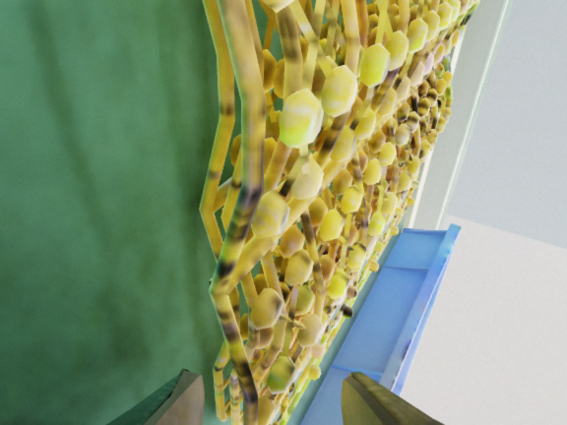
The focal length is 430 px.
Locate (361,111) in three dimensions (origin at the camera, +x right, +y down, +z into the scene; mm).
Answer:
(19, -25, 107)

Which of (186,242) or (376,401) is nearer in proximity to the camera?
(376,401)

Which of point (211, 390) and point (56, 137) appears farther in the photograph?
point (211, 390)

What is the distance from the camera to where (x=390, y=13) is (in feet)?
0.400

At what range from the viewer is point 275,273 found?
0.357 feet

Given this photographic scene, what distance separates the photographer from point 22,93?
0.198 feet

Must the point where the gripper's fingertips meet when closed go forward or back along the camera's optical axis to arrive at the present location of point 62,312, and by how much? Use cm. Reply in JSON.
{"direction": "back", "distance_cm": 2.7}

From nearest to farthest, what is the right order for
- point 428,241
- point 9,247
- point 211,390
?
point 9,247
point 211,390
point 428,241

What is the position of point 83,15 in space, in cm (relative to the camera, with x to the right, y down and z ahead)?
(-3.1, -3.0, 6.5)

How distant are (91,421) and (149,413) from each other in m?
0.034

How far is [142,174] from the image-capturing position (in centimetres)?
8.8

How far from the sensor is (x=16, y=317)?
71 mm

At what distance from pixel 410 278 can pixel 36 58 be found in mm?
424

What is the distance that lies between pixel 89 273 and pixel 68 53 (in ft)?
0.135

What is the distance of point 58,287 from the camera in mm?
77

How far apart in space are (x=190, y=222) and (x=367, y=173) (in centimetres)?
6.5

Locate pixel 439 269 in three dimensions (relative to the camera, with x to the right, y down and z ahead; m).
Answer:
(0.155, 0.056, 0.435)

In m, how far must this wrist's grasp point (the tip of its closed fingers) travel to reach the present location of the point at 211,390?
0.059

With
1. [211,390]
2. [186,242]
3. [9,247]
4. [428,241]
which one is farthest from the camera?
[428,241]

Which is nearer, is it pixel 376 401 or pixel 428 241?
pixel 376 401

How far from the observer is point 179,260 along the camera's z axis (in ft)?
0.362

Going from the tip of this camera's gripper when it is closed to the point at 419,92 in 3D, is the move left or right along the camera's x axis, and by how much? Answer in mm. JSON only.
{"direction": "right", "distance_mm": 73}

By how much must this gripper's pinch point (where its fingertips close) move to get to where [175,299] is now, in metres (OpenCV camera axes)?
(-0.025, -0.015, 0.008)

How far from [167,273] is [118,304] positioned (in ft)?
0.053

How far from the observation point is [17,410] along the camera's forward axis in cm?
7.7

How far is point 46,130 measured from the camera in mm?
66

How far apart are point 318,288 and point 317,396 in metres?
0.253
